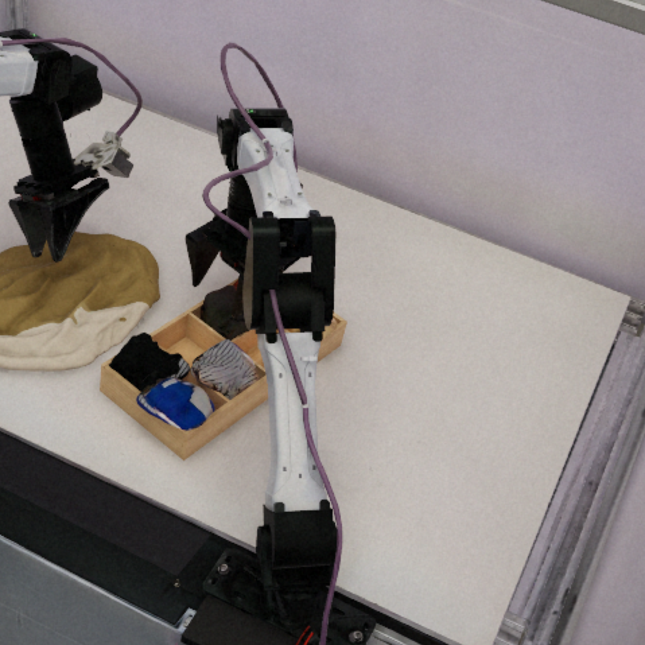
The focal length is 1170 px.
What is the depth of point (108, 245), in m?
1.71
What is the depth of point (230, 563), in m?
1.38
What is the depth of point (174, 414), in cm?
147.3
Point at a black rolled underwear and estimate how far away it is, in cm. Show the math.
Location: (142, 372)
Endpoints: (134, 386), (163, 350)
Span in pixels = √((163 - 134)² + (386 - 350)²) = 46 px
Actual span ≈ 6.1 cm
Distance from the camera = focal length × actual span / span in pixels = 1170 × 6.1 / 46 = 155.2 cm
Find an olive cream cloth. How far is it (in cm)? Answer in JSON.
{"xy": [35, 314], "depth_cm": 161.3}
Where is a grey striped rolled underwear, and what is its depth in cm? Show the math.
Location: (240, 370)
Endpoints: (209, 348), (240, 393)
Span in pixels = √((240 - 209)² + (393 - 348)²) = 55 px
Actual span ≈ 7.4 cm
Distance from the camera = focal length × actual span / span in pixels = 1170 × 7.4 / 55 = 157.4 cm
